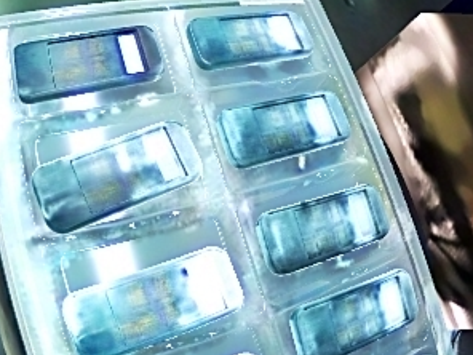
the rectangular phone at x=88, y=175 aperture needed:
5.3 centimetres
